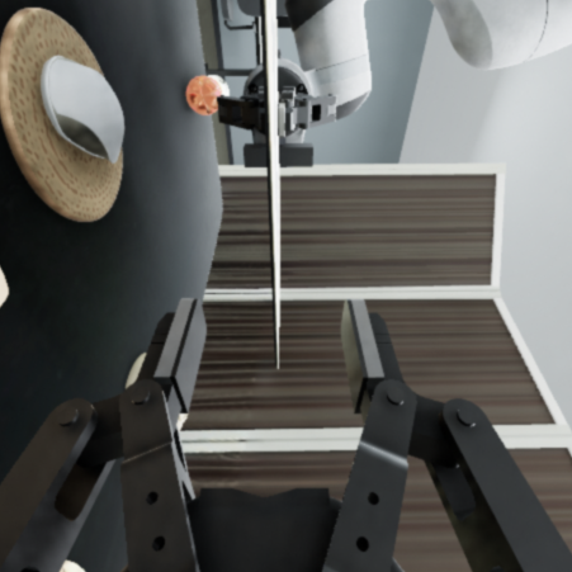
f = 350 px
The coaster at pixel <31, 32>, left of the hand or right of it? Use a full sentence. To bring the tool in line with the coaster, nudge it left.
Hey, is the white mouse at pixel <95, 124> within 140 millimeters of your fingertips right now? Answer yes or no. No.
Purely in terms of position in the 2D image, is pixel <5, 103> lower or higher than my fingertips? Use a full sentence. In the 2D image, pixel <5, 103> appears higher than the fingertips.
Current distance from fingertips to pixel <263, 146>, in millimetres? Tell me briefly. The separation between the fingertips and pixel <263, 146> measures 366 millimeters.
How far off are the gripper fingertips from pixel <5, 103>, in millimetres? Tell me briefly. Measured from the fingertips, pixel <5, 103> is 221 millimeters away.
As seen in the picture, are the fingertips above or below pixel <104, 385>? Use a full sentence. In the picture, the fingertips are above pixel <104, 385>.
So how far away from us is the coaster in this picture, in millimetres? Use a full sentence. In this image, the depth of the coaster is roughly 235 millimeters.
